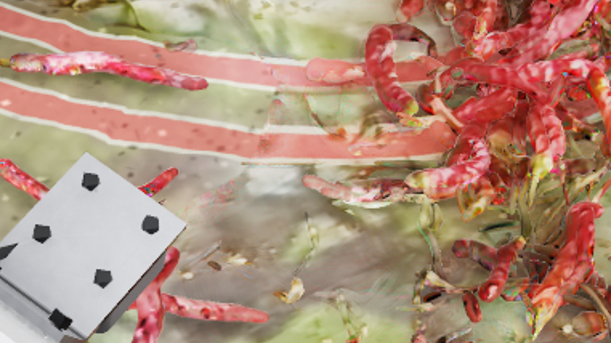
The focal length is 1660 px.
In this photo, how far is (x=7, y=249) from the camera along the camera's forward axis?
0.34 meters

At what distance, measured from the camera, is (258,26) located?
792 millimetres

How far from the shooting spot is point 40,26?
2.579 ft

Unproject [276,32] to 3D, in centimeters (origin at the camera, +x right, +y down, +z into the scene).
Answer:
(-1.4, -6.6, 78.9)

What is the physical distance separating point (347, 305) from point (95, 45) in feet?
0.64

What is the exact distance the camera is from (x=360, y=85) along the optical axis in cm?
76.8

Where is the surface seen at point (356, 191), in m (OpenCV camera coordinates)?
(0.022, 0.008, 0.701)

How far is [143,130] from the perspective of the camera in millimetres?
739

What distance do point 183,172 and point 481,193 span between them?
130 mm

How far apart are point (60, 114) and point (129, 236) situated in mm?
408

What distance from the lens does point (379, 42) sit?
0.77 meters

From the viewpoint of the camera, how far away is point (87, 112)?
745 millimetres

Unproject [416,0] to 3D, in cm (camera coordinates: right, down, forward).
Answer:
(5.3, -8.2, 79.7)

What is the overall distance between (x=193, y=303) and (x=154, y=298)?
183 mm

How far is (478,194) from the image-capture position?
28.22 inches

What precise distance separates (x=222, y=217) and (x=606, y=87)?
0.588 feet

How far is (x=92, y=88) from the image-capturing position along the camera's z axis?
75.7 cm
